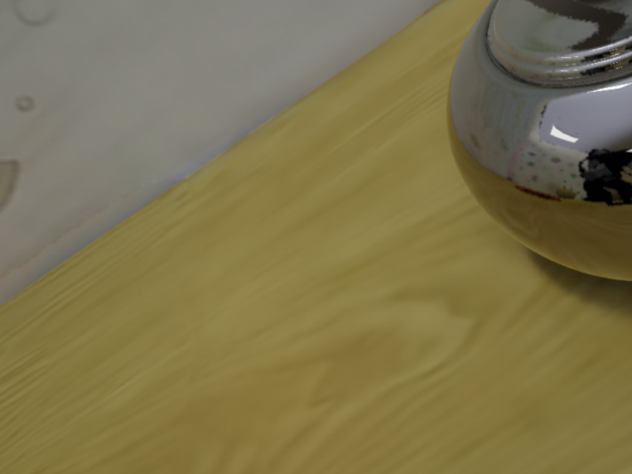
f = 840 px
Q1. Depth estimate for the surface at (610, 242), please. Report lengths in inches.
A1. 10.0 inches

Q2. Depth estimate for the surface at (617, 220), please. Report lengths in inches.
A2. 9.7 inches

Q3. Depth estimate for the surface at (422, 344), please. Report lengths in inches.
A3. 12.8 inches

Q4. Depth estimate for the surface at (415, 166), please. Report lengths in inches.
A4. 15.5 inches

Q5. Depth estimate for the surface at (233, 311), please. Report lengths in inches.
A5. 15.6 inches

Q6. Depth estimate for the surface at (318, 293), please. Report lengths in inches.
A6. 14.7 inches

